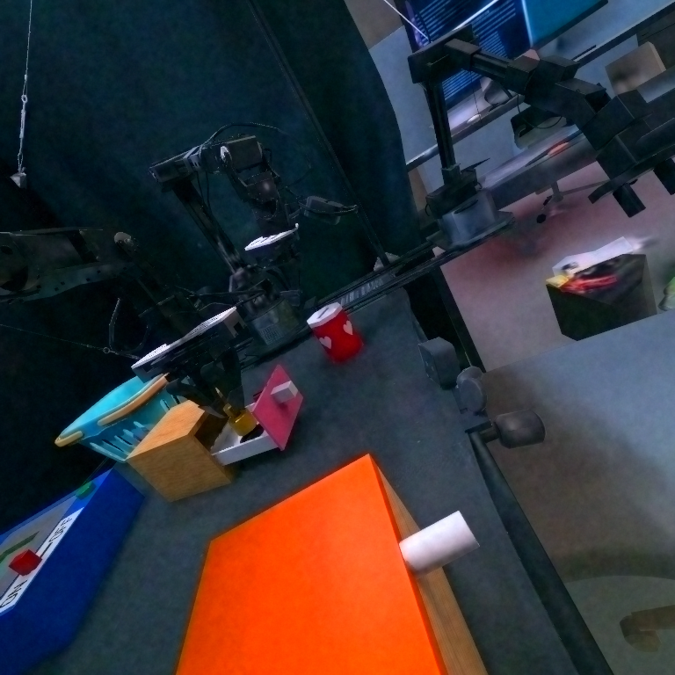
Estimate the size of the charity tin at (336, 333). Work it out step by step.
Physical size ≈ 10.2 cm
Edges: (320, 308), (351, 356)
Size in the image = √((351 - 320)² + (356 - 308)²) = 57 px
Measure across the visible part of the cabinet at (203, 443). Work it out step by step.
Physical size ≈ 24.1 cm
Edges: (136, 470), (300, 405)
Size in the image = √((300 - 136)² + (470 - 405)²) = 176 px
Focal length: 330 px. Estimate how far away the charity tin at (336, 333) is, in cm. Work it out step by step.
Distance from the camera = focal length · physical size / size in the image = 330 · 10.2 / 57 = 59.1 cm
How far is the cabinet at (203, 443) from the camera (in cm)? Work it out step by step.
Distance from the camera = focal length · physical size / size in the image = 330 · 24.1 / 176 = 45.2 cm
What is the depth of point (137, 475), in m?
0.63
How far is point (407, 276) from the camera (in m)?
0.75
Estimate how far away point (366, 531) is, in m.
0.16
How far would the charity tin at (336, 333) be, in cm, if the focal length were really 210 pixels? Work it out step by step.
Distance from the camera = focal length · physical size / size in the image = 210 · 10.2 / 57 = 37.6 cm
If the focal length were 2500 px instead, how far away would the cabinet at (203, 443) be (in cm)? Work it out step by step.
Distance from the camera = focal length · physical size / size in the image = 2500 · 24.1 / 176 = 342.3 cm
